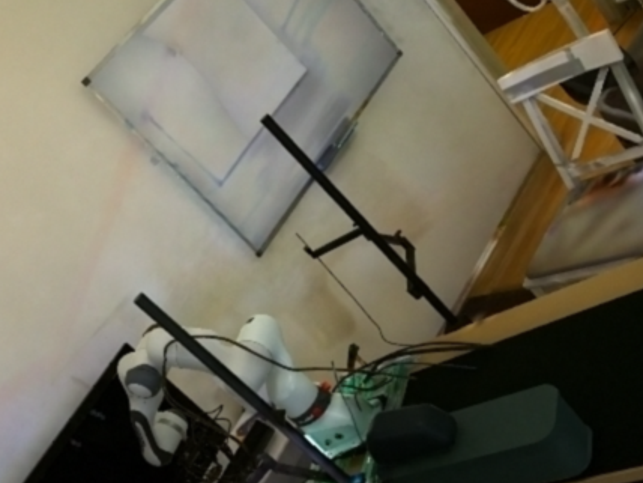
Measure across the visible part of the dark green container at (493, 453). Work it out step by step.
Actual size: about 44.9 cm
Edges: (377, 476), (584, 424)
Size in pixels = sqrt((584 - 377)^2 + (476 - 424)^2) = 213 px
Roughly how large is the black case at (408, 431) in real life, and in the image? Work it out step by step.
Actual size: about 19.4 cm
Edges: (366, 443), (455, 419)
Size in pixels = sqrt((455 - 366)^2 + (443 - 419)^2) = 92 px
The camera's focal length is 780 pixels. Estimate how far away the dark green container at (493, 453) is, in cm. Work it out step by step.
Depth = focal length * actual size / size in pixels = 780 * 44.9 / 213 = 164.4 cm
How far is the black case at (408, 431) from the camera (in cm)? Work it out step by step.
Depth = focal length * actual size / size in pixels = 780 * 19.4 / 92 = 164.5 cm
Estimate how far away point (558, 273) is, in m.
2.51
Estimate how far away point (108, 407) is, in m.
2.61
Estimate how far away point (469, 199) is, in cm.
379.9
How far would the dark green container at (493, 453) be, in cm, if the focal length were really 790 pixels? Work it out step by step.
Depth = focal length * actual size / size in pixels = 790 * 44.9 / 213 = 166.5 cm
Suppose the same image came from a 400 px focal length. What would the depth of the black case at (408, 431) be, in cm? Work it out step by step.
Depth = focal length * actual size / size in pixels = 400 * 19.4 / 92 = 84.3 cm
